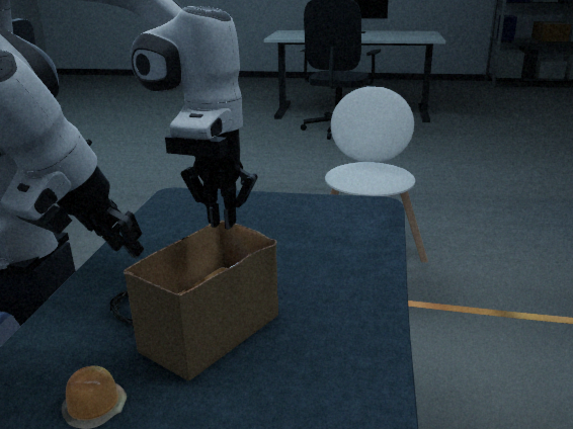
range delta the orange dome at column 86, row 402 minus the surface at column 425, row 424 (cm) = -97.0
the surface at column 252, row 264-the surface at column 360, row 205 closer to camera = surface at column 252, row 264
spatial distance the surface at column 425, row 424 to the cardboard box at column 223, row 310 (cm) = 114.9
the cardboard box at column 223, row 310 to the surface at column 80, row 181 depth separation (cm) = 17.1
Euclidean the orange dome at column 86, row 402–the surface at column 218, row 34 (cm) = 56.0
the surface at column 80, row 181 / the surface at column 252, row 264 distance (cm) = 32.3
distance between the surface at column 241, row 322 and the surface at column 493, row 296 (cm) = 179.8
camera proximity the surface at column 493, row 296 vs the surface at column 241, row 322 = surface at column 241, row 322
